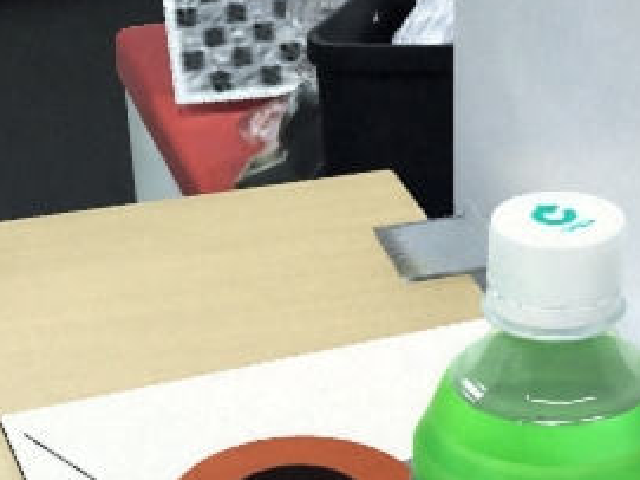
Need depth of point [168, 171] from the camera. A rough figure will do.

About 160cm

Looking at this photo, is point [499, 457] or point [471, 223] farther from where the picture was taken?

Point [471, 223]

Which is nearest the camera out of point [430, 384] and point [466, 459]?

Point [466, 459]

